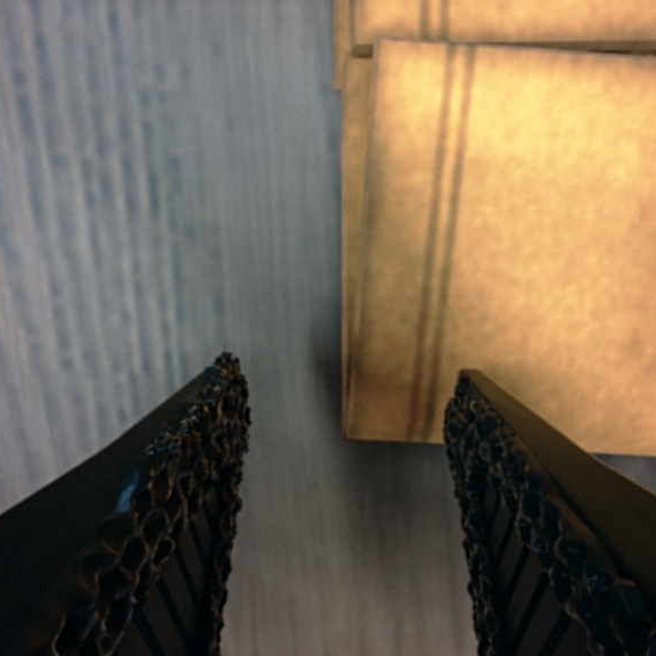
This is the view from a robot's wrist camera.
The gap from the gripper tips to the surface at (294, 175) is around 52 millimetres.
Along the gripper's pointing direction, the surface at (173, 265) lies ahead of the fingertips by 33 millimetres.
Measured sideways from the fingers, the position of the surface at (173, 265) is 42 millimetres left.
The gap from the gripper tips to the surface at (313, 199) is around 46 millimetres.
